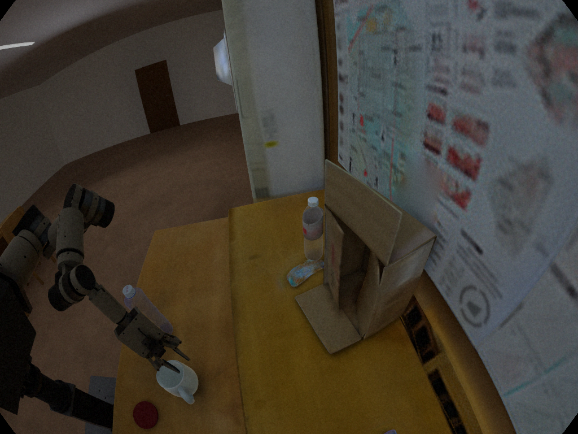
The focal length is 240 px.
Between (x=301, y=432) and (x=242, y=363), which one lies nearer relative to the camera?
(x=301, y=432)

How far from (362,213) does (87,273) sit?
0.534 meters

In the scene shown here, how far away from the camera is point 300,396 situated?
0.455 meters

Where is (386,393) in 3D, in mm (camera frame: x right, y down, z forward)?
(231, 418, 432)

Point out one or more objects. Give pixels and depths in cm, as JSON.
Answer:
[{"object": "cardboard box", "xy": [378, 237], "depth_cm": 38.1}, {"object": "red round coaster", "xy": [144, 415], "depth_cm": 42.3}, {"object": "water bottle", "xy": [313, 239], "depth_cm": 73.5}]

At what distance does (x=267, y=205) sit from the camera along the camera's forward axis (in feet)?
3.554

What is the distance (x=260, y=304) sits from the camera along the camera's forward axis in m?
0.680

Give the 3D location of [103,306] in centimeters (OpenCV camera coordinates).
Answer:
(-35.5, 17.1, 34.2)

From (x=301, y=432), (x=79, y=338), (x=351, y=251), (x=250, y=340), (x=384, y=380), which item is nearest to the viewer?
(x=301, y=432)

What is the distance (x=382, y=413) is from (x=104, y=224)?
842mm

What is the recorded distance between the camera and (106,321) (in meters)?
1.421

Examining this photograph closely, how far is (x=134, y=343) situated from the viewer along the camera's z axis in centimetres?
38.3

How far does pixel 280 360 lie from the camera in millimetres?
535

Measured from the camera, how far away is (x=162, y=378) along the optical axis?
47.1cm

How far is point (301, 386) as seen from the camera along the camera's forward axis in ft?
1.558

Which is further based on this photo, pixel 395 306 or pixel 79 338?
pixel 79 338

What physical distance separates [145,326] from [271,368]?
31.8 cm

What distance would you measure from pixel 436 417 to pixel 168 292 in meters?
0.930
